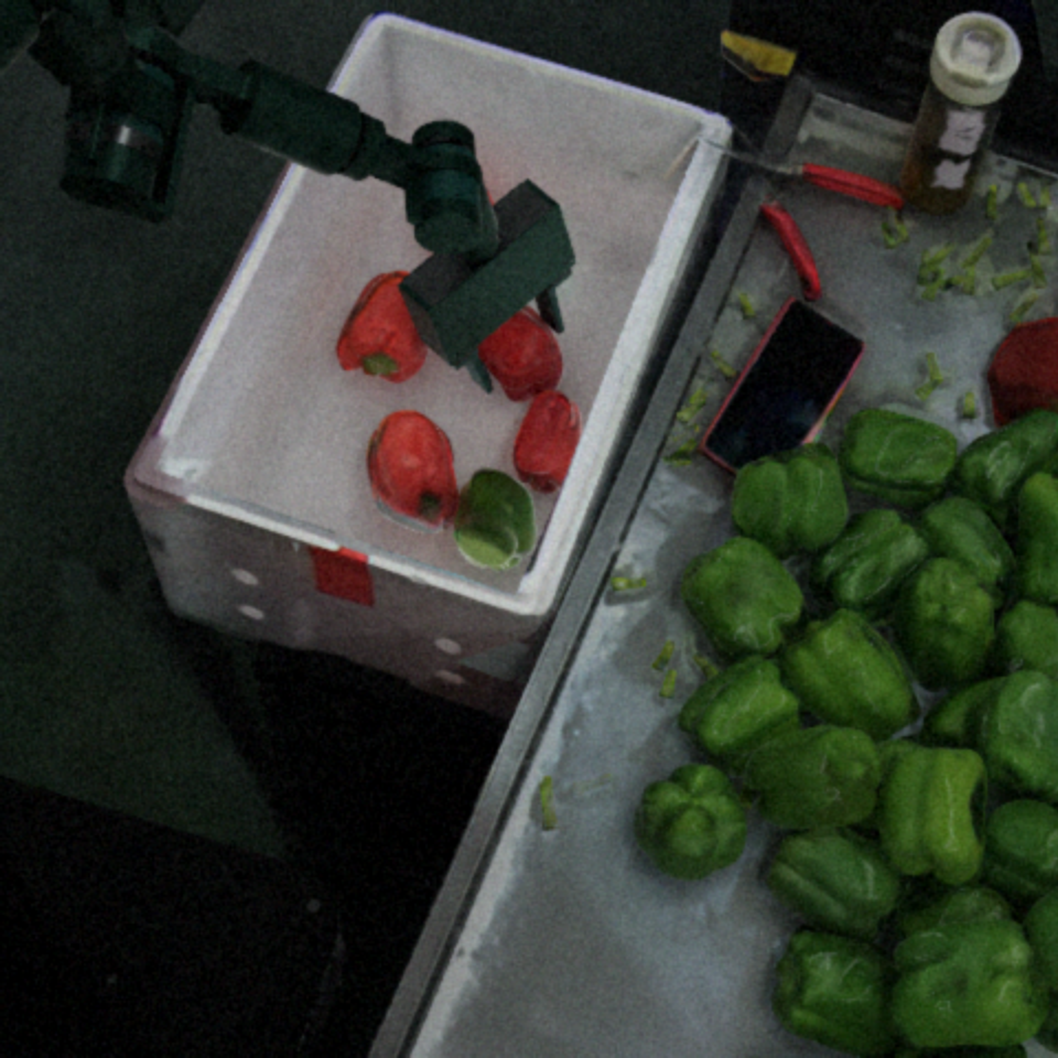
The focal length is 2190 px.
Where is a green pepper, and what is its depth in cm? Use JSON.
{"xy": [827, 671], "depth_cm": 166.7}
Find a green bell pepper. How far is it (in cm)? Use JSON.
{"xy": [684, 827], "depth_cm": 157.9}
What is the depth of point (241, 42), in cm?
293.4
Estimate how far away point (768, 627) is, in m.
1.696
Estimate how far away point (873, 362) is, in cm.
187.0
